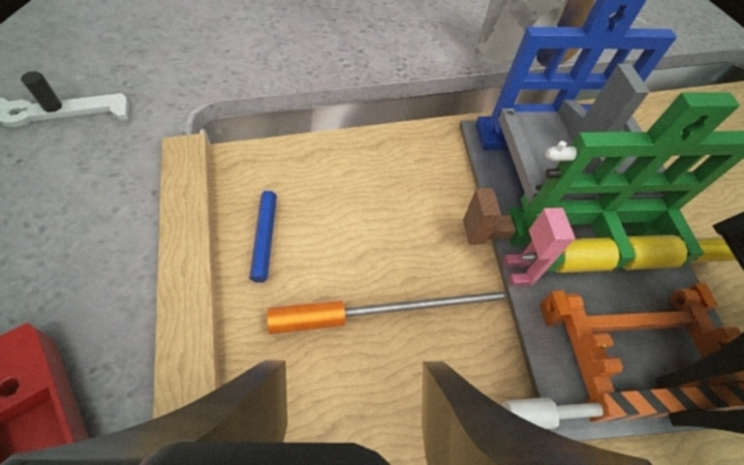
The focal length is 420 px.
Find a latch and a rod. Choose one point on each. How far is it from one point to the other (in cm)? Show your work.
Latch: pixel (28, 110), depth ~ 33.9 cm
Rod: pixel (303, 318), depth ~ 25.8 cm
Difference across the image ~ 28.2 cm
Depth difference = 33.9 - 25.8 = 8.1 cm
Total distance = sqrt(difference across the image**2 + depth difference**2) = sqrt(28.2**2 + 8.1**2) = 29.3 cm
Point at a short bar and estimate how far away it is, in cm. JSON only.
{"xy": [261, 261], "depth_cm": 28.3}
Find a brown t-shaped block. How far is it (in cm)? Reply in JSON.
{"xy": [480, 214], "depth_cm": 27.6}
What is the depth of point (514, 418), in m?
0.079
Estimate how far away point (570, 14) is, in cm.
32.0
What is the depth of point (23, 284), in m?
0.267
